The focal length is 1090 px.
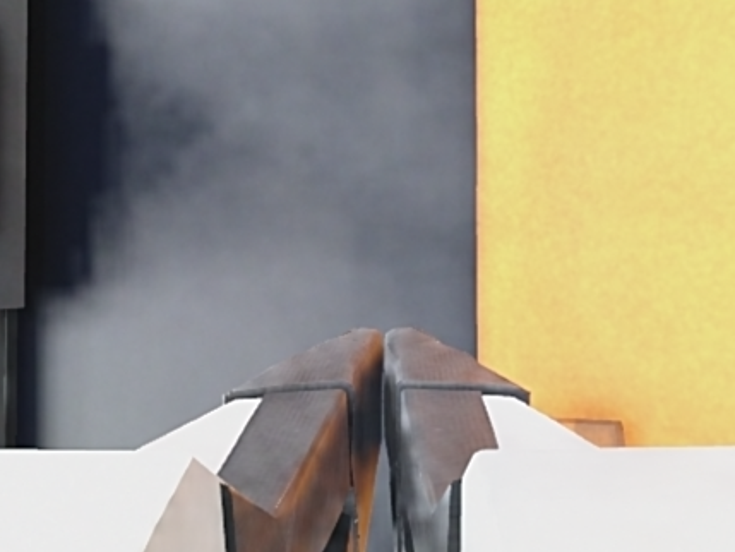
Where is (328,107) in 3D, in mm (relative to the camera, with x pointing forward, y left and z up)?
(408, 15, 63)

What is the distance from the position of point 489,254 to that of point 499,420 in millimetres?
254

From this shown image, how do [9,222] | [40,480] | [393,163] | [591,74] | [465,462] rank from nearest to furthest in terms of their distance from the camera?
1. [40,480]
2. [465,462]
3. [591,74]
4. [393,163]
5. [9,222]

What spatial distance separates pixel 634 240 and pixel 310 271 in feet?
0.480

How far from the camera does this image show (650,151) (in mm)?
305

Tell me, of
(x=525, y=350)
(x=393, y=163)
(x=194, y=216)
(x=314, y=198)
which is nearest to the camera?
(x=525, y=350)

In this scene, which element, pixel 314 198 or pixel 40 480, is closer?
pixel 40 480

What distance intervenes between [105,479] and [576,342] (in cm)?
28.1

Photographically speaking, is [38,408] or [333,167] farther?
[38,408]

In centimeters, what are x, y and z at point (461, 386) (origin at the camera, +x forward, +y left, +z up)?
(10.5, -0.9, -1.1)

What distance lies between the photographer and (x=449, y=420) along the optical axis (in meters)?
0.096

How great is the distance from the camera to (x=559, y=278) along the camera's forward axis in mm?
329

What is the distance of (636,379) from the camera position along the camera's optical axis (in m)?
0.312

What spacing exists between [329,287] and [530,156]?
10.8 cm

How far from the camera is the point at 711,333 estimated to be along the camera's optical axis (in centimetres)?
29.4

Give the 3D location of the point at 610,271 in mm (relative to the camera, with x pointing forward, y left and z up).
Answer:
(316, -71, 1)

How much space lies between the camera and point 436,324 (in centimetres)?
37.3

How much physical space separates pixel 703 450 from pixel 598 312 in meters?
0.268

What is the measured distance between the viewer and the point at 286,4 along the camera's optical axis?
423 mm

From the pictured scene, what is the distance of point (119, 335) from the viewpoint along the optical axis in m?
0.517

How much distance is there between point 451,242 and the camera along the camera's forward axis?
1.203ft

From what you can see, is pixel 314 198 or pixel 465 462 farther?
pixel 314 198

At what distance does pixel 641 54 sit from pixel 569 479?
0.270 meters
